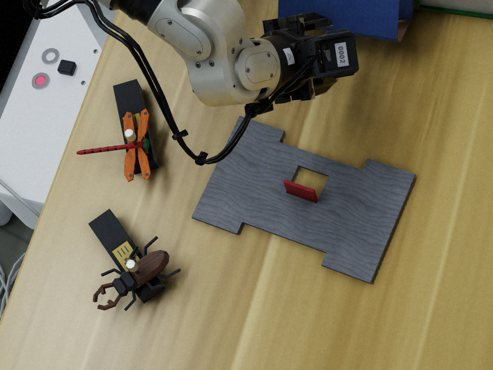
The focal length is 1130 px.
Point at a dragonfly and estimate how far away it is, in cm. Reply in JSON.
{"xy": [138, 146], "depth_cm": 112.8}
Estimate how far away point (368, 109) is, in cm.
113.9
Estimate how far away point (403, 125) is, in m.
1.125
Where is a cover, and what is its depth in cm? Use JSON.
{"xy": [255, 177], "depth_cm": 112.5}
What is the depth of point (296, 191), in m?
1.098
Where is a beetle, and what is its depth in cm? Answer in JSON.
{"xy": [125, 285], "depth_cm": 107.1}
